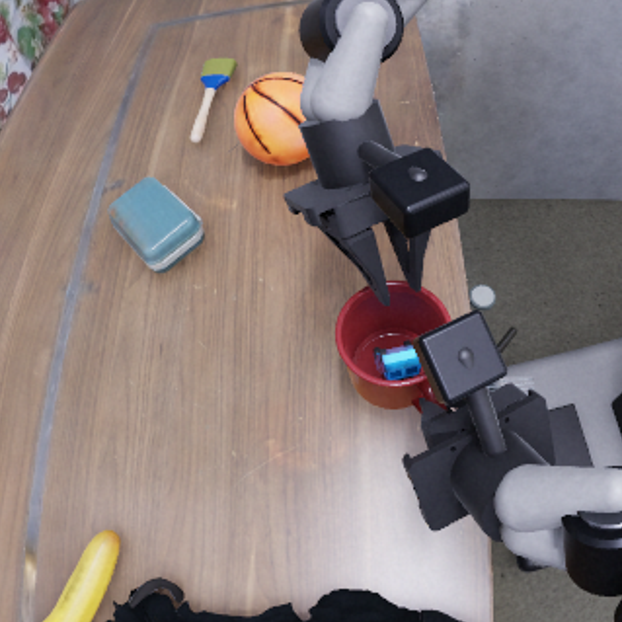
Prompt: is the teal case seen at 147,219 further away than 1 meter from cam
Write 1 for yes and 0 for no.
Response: 0

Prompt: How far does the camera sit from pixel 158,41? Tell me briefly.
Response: Pixel 158,41 appears at a camera distance of 0.881 meters.

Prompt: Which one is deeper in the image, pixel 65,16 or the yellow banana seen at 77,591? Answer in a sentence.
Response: Ranking the yellow banana seen at 77,591 and pixel 65,16 by depth, the farther comes out as pixel 65,16.

